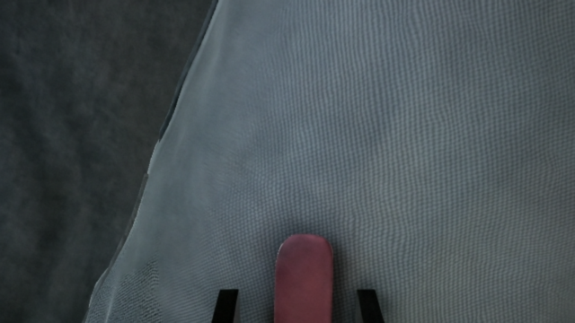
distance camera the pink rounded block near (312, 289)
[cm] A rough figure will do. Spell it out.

seventeen centimetres

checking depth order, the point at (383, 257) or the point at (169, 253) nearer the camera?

the point at (383, 257)

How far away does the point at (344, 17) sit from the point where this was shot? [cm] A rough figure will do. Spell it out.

sixteen centimetres

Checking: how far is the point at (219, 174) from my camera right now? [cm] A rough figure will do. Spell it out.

nineteen centimetres

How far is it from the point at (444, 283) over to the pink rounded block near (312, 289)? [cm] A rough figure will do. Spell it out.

five centimetres

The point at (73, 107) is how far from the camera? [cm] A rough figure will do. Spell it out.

thirty-six centimetres

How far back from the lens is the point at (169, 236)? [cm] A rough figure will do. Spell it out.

twenty centimetres

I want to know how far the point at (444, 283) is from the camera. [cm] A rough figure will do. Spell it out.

seventeen centimetres

